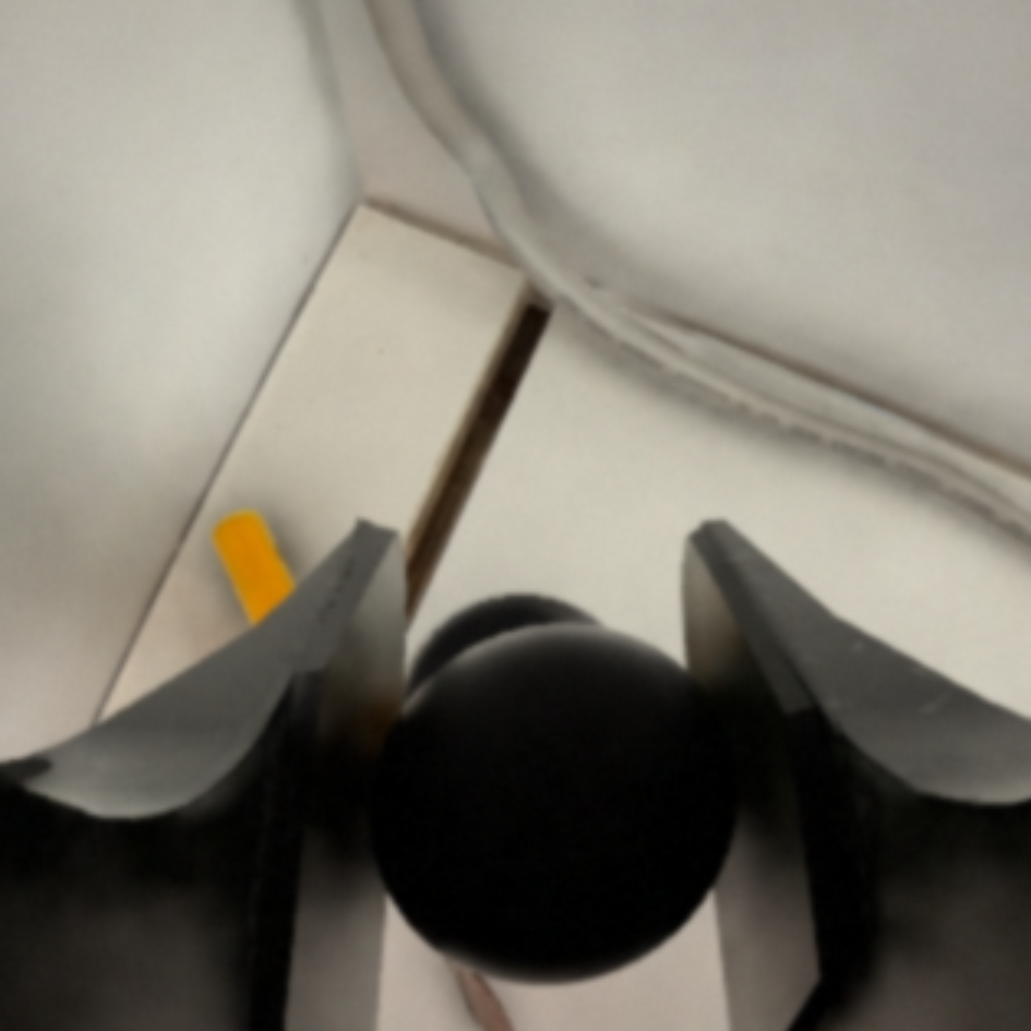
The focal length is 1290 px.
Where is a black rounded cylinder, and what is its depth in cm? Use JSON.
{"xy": [538, 810], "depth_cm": 9.6}
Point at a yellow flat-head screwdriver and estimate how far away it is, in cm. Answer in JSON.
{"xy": [250, 535], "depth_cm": 28.5}
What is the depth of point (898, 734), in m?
0.080
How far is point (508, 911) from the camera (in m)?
0.095
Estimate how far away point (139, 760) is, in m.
0.079
